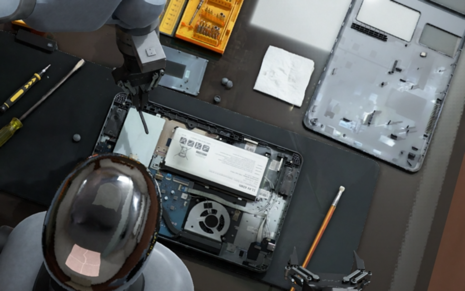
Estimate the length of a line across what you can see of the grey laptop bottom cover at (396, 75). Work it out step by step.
Actual size ≈ 24.7 cm
Opposite edges: (331, 49), (446, 96)
Apparent size = √((446 - 331)² + (96 - 49)²) = 124 px
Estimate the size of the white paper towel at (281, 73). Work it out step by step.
Actual size ≈ 9.8 cm
Opposite edges: (261, 66), (307, 84)
Apparent size = √((307 - 261)² + (84 - 66)²) = 49 px
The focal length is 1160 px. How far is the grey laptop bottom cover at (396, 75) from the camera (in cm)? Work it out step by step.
Distance from the camera = focal length × actual size / apparent size = 1160 × 24.7 / 124 = 231.1 cm
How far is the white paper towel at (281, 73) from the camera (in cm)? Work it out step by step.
Distance from the camera = focal length × actual size / apparent size = 1160 × 9.8 / 49 = 232.0 cm
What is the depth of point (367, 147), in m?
2.25
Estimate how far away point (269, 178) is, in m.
2.19
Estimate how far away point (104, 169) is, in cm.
131.9
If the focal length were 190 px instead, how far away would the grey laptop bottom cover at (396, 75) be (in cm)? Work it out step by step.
Distance from the camera = focal length × actual size / apparent size = 190 × 24.7 / 124 = 37.8 cm
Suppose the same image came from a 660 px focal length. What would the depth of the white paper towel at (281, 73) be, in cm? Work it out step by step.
Distance from the camera = focal length × actual size / apparent size = 660 × 9.8 / 49 = 132.0 cm
